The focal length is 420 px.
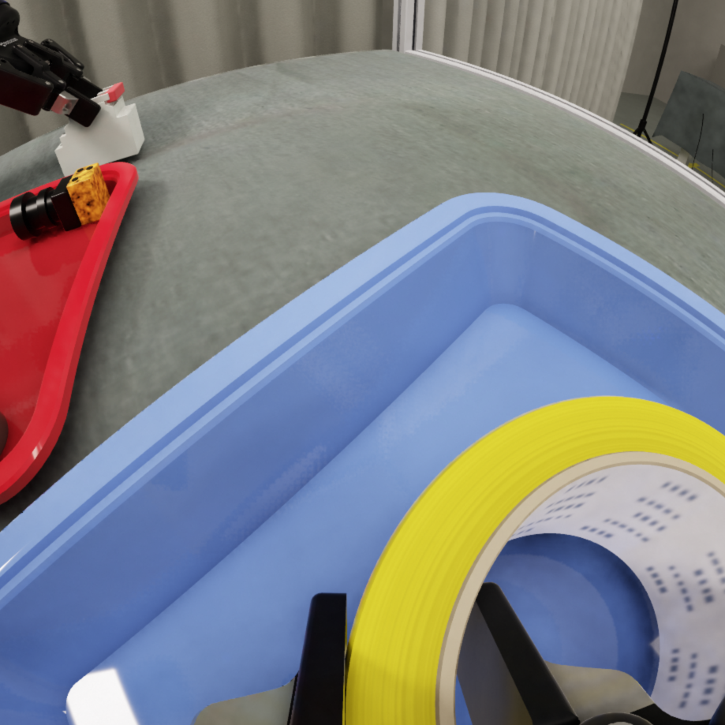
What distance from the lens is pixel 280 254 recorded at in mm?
211

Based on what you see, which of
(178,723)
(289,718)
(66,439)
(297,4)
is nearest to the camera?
(289,718)

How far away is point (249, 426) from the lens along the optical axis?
0.395 ft

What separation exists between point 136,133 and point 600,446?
0.395 m

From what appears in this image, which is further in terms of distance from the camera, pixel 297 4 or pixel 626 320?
pixel 297 4

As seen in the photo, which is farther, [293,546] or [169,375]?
[169,375]

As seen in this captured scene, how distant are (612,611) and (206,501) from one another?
0.436ft

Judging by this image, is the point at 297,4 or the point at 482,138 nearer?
the point at 482,138

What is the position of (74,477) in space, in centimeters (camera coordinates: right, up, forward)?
(-7.9, -3.2, 9.4)

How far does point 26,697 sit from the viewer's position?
6.9 centimetres

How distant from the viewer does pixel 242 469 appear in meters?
0.119

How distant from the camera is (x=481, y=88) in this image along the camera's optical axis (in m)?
0.443

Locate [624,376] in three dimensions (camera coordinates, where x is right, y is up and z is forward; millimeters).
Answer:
(115, -6, 161)

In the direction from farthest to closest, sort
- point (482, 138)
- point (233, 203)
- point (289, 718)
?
1. point (482, 138)
2. point (233, 203)
3. point (289, 718)

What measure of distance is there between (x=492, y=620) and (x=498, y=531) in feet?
0.049

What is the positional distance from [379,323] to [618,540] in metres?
0.106

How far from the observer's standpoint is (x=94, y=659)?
0.290ft

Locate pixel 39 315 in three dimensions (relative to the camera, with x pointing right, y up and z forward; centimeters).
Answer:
(-17.7, 2.7, 18.3)

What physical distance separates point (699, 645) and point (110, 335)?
0.252 m

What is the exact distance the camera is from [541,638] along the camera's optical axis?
9.9 cm

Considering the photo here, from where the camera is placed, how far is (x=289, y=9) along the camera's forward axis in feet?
1.620

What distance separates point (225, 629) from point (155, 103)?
57.5 centimetres

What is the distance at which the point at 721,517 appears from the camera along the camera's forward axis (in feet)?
0.216
